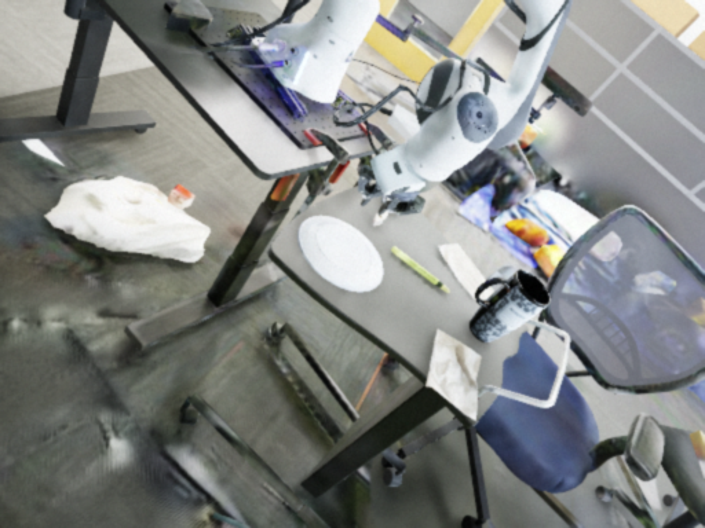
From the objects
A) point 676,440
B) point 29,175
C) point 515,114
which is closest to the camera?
point 515,114

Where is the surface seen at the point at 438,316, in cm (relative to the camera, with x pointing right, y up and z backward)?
(17.4, -10.7, -101.6)

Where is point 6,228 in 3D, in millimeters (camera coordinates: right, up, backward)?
(-971, 98, -1406)

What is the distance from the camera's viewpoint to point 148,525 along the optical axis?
1.126 meters

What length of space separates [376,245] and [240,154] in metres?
0.339

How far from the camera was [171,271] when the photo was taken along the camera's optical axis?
161.4 centimetres

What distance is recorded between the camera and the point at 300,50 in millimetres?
1048

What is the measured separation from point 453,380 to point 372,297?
209 mm

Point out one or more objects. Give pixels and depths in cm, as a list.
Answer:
- table [386, 420]: 106.5 cm
- chair [639, 349]: 153.6 cm
- white plastic bag [119, 205]: 159.5 cm
- crumpled paper towel [461, 389]: 89.8 cm
- white plate [339, 252]: 95.8 cm

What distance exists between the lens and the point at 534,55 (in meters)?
0.756

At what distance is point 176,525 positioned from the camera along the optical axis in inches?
45.53

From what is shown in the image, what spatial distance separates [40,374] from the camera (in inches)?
47.65

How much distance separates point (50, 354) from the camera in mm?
1253

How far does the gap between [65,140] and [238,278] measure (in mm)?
860

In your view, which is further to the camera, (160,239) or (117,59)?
(117,59)

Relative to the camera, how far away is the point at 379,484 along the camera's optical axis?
4.965 feet

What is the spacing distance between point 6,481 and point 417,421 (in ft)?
2.835

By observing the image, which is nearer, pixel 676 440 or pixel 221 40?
pixel 221 40
